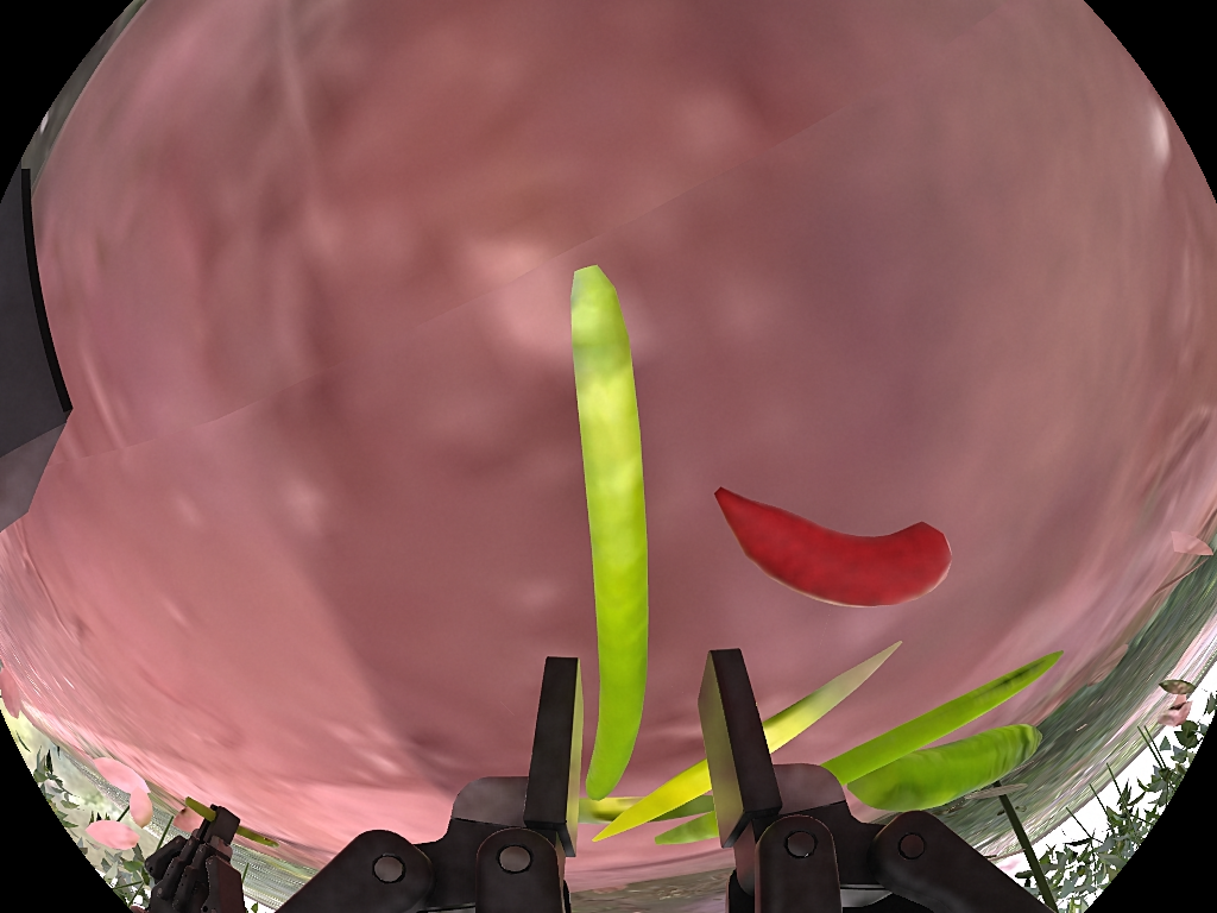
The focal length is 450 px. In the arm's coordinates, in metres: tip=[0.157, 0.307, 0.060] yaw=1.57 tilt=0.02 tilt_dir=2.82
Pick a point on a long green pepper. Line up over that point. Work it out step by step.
Long green pepper: at (596, 301)
Where the gripper would land: (640, 666)
Offset right in the image ≈ -0.009 m
Offset up in the image ≈ 0.078 m
Image right, in the arm's axes = (cos(yaw), sin(yaw)) = (cos(1.57), sin(1.57)) = (0.001, 1.000)
Image up, in the arm's axes = (-sin(yaw), cos(yaw)) = (-1.000, 0.001)
Move = offset right * image right + offset up * image up = -0.009 * (0.001, 1.000) + 0.078 * (-1.000, 0.001) = (-0.078, -0.009) m
Goal = tip + move = (0.157, 0.307) + (-0.078, -0.009) = (0.079, 0.298) m
Distance to move = sqrt((-0.078)^2 + (-0.009)^2) = 0.079 m
Lined up before the move (within 0.02 m)? 0.079 >= 0.02, so no
